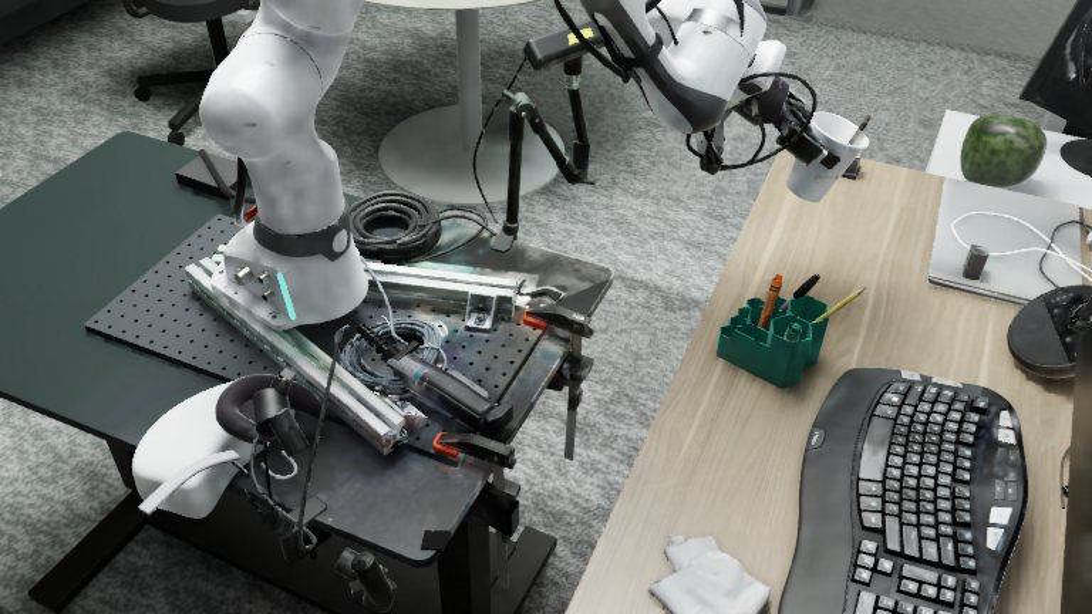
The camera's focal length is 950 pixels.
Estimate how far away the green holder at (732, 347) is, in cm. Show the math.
True size ~ 11.7 cm
Edges: (753, 375), (790, 300)
Size in pixels = sqrt((790 - 753)**2 + (375 - 300)**2) = 84 px
Distance = focal length * true size / size in pixels = 950 * 11.7 / 84 = 132.3 cm
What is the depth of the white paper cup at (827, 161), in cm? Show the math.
True size ~ 12.7 cm
Edges: (811, 201), (845, 119)
Size in pixels = sqrt((845 - 811)**2 + (201 - 119)**2) = 89 px
Distance = focal length * true size / size in pixels = 950 * 12.7 / 89 = 135.6 cm
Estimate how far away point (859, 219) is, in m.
1.62
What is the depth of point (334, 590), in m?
1.86
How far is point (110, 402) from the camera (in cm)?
126.9
